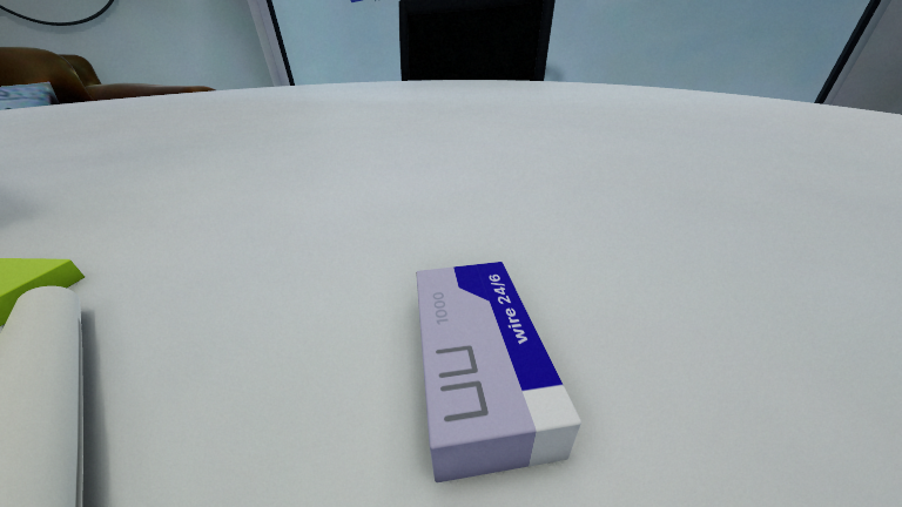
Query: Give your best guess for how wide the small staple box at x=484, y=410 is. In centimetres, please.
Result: ~2.7 cm
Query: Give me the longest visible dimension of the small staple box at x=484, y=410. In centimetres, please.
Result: ~5.1 cm
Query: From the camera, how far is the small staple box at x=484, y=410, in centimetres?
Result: ~5.7 cm
